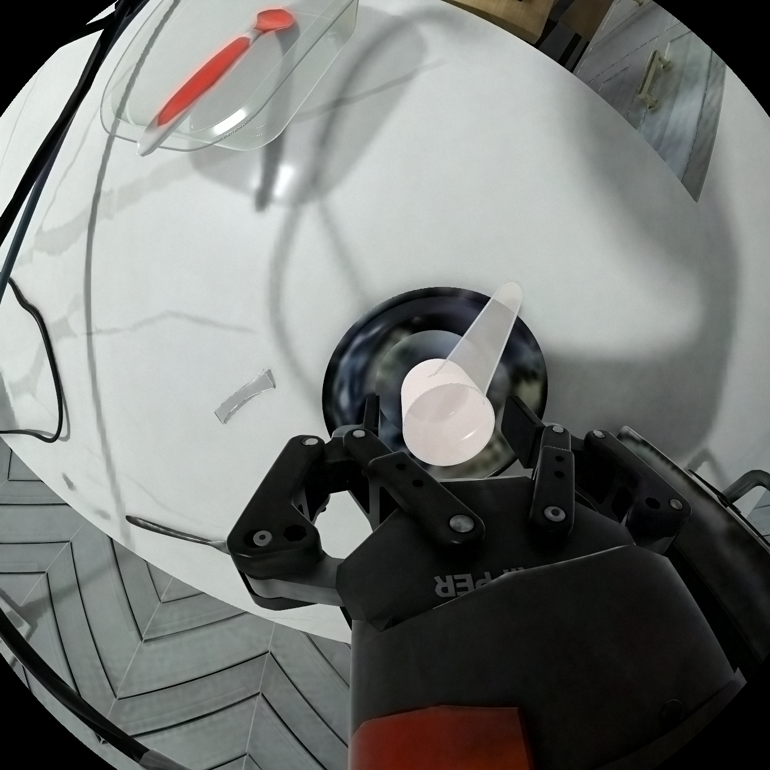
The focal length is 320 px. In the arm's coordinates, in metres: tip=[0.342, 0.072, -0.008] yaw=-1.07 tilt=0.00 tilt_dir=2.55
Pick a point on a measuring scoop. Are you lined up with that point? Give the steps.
Measuring scoop: pixel (432, 434)
Spot straight below the gripper: (433, 383)
Gap right in the picture ≈ -0.001 m
Gap up in the picture ≈ -0.027 m
Picture right, in the arm's axes = (cos(yaw), sin(yaw)) = (cos(-1.07), sin(-1.07)) = (0.480, -0.877)
Picture up, in the arm's axes = (-sin(yaw), cos(yaw)) = (0.877, 0.480)
Move = gap right × picture right + gap up × picture up = -0.001 × (0.480, -0.877) + (-0.027) × (0.877, 0.480) = (-0.024, -0.012) m
New position = tip + move = (0.342, 0.072) + (-0.024, -0.012) = (0.318, 0.060) m
Length of the move = √((-0.024)² + (-0.012)²) = 0.027 m
Lined up (within 0.02 m)? 0.027 ≥ 0.02, so no
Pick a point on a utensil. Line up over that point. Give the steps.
Utensil: pixel (153, 528)
Spot straight below the gripper: (433, 383)
Gap right in the picture ≈ -0.278 m
Gap up in the picture ≈ -0.167 m
Picture right, in the arm's axes = (cos(yaw), sin(yaw)) = (cos(-1.07), sin(-1.07)) = (0.480, -0.877)
Picture up, in the arm's axes = (-sin(yaw), cos(yaw)) = (0.877, 0.480)
Move = gap right × picture right + gap up × picture up = -0.278 × (0.480, -0.877) + (-0.167) × (0.877, 0.480) = (-0.280, 0.164) m
New position = tip + move = (0.342, 0.072) + (-0.280, 0.164) = (0.062, 0.236) m
Length of the move = √((-0.280)² + 0.164²) = 0.324 m
Lined up already (within 0.02 m)? 0.324 ≥ 0.02, so no
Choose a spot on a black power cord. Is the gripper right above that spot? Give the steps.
Black power cord: pixel (43, 330)
Spot straight below the gripper: (433, 383)
Gap right in the picture ≈ -0.356 m
Gap up in the picture ≈ 0.054 m
Picture right, in the arm's axes = (cos(yaw), sin(yaw)) = (cos(-1.07), sin(-1.07)) = (0.480, -0.877)
Picture up, in the arm's axes = (-sin(yaw), cos(yaw)) = (0.877, 0.480)
Move = gap right × picture right + gap up × picture up = -0.356 × (0.480, -0.877) + 0.054 × (0.877, 0.480) = (-0.124, 0.338) m
New position = tip + move = (0.342, 0.072) + (-0.124, 0.338) = (0.218, 0.410) m
Length of the move = √((-0.124)² + 0.338²) = 0.360 m
Lined up (within 0.02 m)? 0.360 ≥ 0.02, so no
